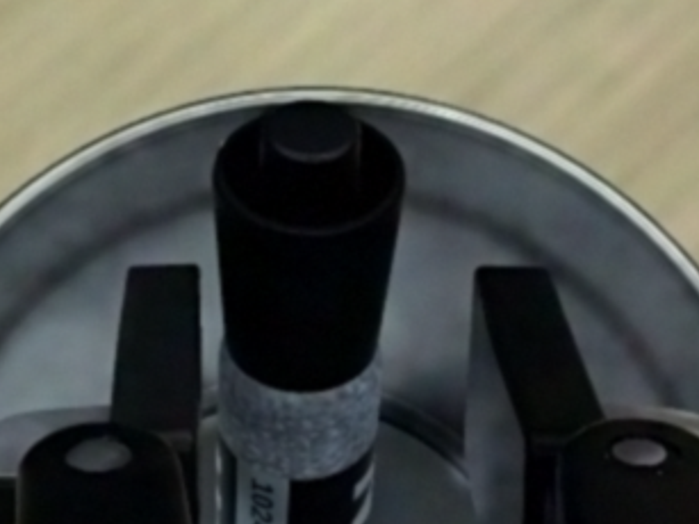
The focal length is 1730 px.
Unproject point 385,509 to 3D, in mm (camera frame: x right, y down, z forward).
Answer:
(5, 37, 259)

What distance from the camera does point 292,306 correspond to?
16.2cm

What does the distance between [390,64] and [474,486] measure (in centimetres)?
14.0

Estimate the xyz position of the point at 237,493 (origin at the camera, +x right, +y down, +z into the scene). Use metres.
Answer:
(-0.012, 0.025, 0.186)

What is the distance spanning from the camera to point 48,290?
0.184 m

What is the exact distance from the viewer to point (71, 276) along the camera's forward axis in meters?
0.186

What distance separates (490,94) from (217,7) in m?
0.049

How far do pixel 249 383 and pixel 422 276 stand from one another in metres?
0.042

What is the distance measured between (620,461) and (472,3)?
7.13 inches

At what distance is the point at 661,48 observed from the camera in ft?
0.981

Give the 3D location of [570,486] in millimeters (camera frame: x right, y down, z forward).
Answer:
(16, 16, 125)

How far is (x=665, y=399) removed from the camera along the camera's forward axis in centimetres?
18.4

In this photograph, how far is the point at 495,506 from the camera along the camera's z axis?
0.153 m

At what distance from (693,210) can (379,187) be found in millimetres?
134

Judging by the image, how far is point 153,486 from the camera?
0.122 meters

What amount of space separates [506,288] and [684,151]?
0.138m

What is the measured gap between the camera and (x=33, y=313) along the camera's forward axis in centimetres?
18.5

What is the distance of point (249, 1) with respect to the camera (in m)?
0.297
